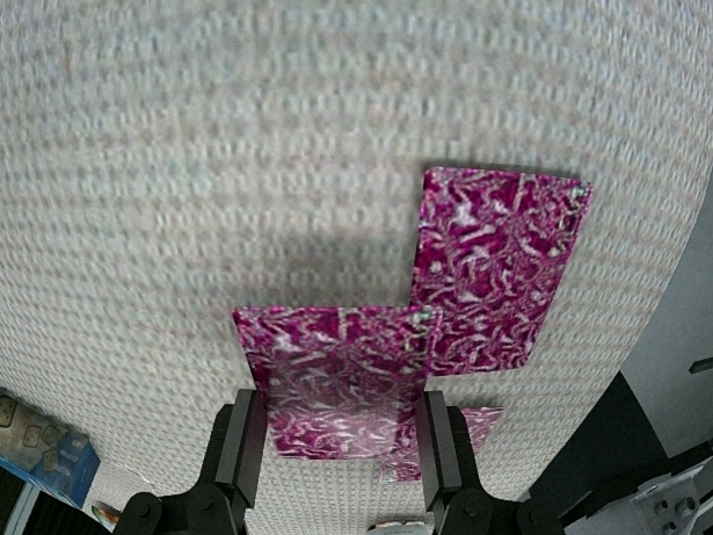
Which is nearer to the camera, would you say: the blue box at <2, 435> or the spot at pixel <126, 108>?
the spot at pixel <126, 108>

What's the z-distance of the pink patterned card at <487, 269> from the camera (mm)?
116 mm

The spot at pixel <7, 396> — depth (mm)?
178 mm

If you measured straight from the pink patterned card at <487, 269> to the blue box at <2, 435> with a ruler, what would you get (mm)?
338 mm

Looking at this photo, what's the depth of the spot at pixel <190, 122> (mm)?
91 mm

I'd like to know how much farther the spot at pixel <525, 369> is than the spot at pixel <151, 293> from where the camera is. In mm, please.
25 mm

